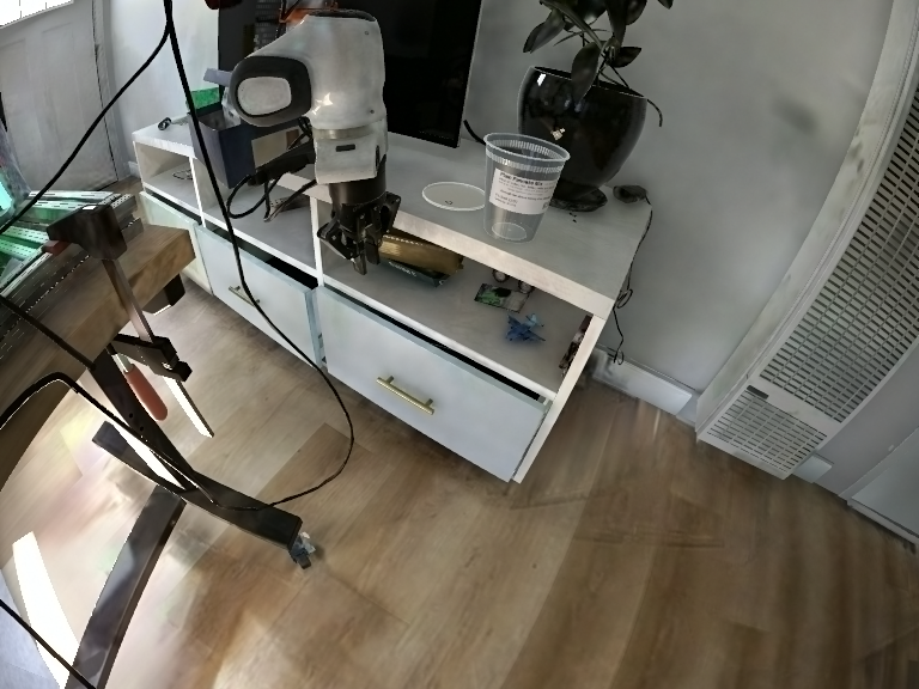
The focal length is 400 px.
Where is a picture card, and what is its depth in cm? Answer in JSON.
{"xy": [492, 296], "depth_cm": 78.6}
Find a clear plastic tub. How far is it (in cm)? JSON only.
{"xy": [529, 176], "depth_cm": 45.9}
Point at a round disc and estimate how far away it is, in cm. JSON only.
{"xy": [451, 201], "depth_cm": 61.9}
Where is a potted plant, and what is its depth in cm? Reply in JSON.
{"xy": [554, 117], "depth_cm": 53.8}
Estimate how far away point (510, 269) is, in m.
0.539
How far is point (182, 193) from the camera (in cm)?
102.2
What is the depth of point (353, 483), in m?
0.883
